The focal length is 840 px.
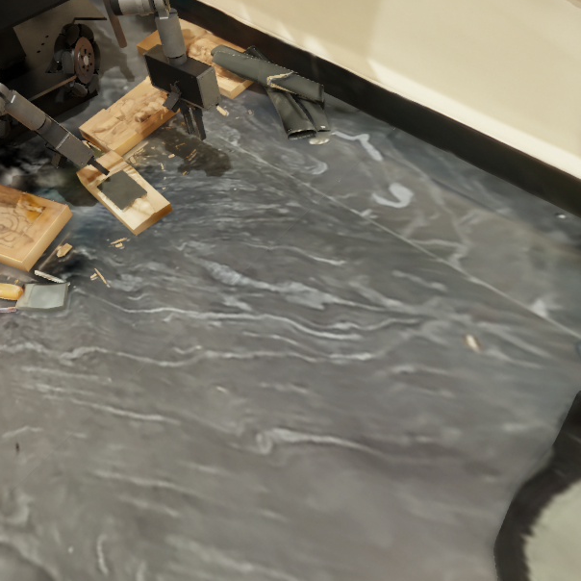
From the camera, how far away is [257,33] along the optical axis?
2056mm

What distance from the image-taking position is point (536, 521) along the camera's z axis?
1.347 metres

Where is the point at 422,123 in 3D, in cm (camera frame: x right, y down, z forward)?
(29.4, -37.1, 184.8)

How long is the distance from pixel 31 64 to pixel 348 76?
0.749 meters

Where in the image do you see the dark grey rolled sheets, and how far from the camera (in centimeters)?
[270, 70], 199.9 centimeters

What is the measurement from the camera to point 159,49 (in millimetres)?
1663

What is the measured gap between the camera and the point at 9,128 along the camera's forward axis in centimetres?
199.1

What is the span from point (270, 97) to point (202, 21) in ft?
1.136

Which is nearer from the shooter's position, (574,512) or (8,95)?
(574,512)

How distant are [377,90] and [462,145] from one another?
235mm

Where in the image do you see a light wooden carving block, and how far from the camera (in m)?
(135, 220), 1.832 m

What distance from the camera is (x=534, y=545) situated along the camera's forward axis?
4.348ft

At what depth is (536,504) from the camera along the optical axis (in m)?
1.363

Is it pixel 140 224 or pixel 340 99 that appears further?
pixel 340 99

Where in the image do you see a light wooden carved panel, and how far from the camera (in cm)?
(20, 214), 187.7 cm

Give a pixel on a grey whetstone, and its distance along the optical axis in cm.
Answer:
(58, 294), 175.0 cm

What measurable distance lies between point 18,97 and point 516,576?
1.247 metres

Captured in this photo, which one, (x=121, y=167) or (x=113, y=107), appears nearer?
(x=121, y=167)

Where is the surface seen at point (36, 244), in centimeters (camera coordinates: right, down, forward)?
(-54.3, -9.8, 181.3)

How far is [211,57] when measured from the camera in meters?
2.131

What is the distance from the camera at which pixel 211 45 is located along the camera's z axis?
2.152 meters
